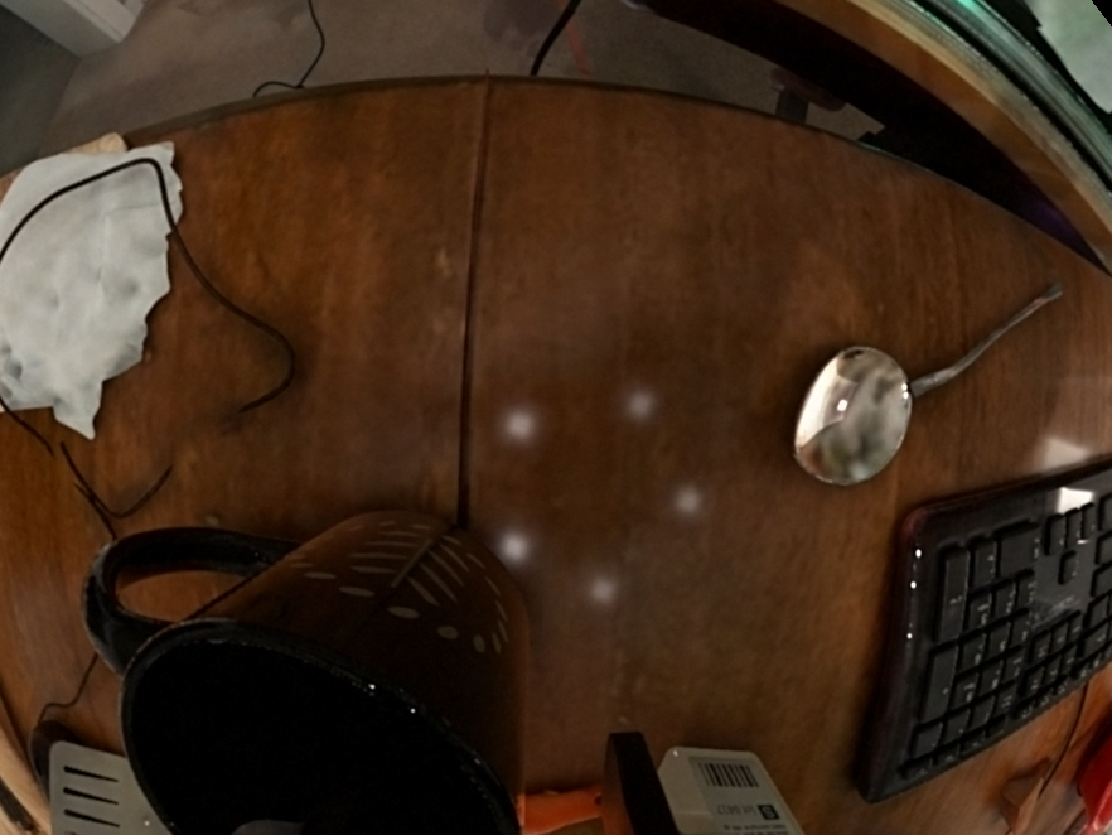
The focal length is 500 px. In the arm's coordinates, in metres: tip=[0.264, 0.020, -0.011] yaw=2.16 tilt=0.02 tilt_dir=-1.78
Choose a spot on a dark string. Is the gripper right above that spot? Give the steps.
Dark string: at (172, 223)
Spot straight below the gripper: (512, 629)
Error right in the image ≈ -0.117 m
Error up in the image ≈ 0.136 m
Image right, in the arm's axes = (cos(yaw), sin(yaw)) = (cos(2.16), sin(2.16)) = (-0.556, 0.831)
Image up, in the arm's axes = (-sin(yaw), cos(yaw)) = (-0.831, -0.556)
Move = error right × image right + error up × image up = -0.117 × (-0.556, 0.831) + 0.136 × (-0.831, -0.556) = (-0.048, -0.173) m
Target = tip + move = (0.264, 0.020) + (-0.048, -0.173) = (0.216, -0.153) m
Distance to move = √((-0.048)² + (-0.173)²) = 0.180 m
Lined up (within 0.02 m)? 0.180 ≥ 0.02, so no
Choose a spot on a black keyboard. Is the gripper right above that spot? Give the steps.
Black keyboard: at (990, 661)
Spot straight below the gripper: (512, 629)
Error right in the image ≈ 0.214 m
Error up in the image ≈ -0.037 m
Image right, in the arm's axes = (cos(yaw), sin(yaw)) = (cos(2.16), sin(2.16)) = (-0.556, 0.831)
Image up, in the arm's axes = (-sin(yaw), cos(yaw)) = (-0.831, -0.556)
Move = error right × image right + error up × image up = 0.214 × (-0.556, 0.831) + (-0.037) × (-0.831, -0.556) = (-0.088, 0.198) m
Target = tip + move = (0.264, 0.020) + (-0.088, 0.198) = (0.176, 0.218) m
Distance to move = √((-0.088)² + 0.198²) = 0.217 m
Lined up (within 0.02 m)? 0.217 ≥ 0.02, so no
